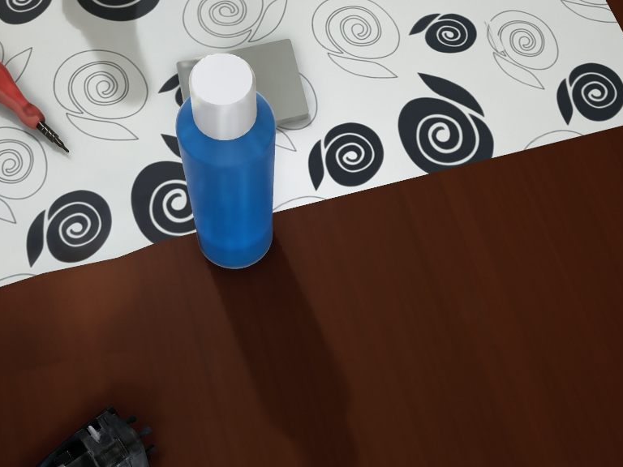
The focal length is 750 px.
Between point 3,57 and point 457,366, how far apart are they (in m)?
0.40

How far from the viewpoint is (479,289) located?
0.52 meters

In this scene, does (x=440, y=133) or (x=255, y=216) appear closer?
(x=255, y=216)

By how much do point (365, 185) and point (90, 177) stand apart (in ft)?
0.65

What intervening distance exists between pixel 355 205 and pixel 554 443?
20.7 cm

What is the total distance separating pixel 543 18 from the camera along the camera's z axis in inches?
24.07

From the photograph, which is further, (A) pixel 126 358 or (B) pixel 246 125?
(A) pixel 126 358

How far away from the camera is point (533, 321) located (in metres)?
0.52

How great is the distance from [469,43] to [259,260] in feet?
0.81

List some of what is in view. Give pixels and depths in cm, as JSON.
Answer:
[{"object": "blue spray can", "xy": [239, 215], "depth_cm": 43.1}]

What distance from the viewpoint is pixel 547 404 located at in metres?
0.49

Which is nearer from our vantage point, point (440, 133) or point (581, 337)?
point (581, 337)

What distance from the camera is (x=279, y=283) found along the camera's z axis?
0.51m

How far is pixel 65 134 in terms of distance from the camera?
1.790ft

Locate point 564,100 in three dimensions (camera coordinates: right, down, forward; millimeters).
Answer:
(196, -103, 583)

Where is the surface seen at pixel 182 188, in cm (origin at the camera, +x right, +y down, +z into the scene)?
(-9.2, -3.2, 53.5)

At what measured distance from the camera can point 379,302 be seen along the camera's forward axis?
51.3 cm

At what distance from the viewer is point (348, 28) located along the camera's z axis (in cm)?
59.6
